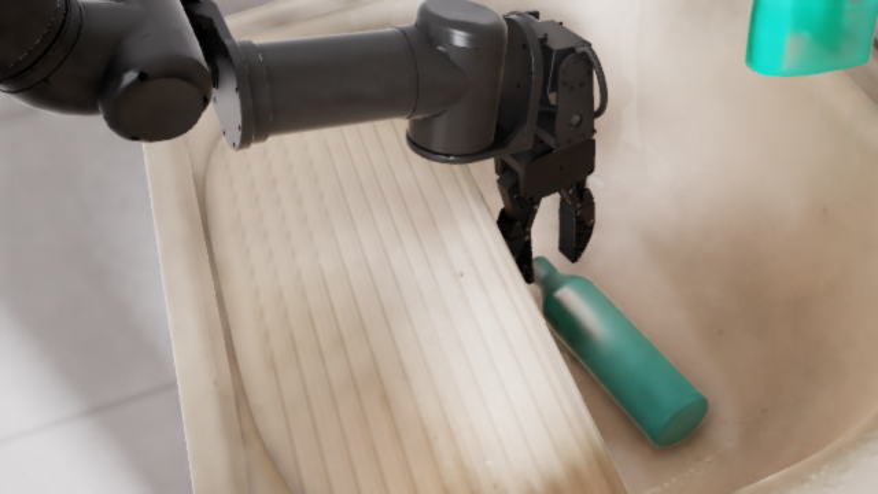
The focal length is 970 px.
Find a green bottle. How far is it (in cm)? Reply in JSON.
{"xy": [619, 372], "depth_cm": 88.8}
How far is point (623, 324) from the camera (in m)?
0.916
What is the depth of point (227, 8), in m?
0.961
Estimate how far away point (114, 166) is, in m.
1.068
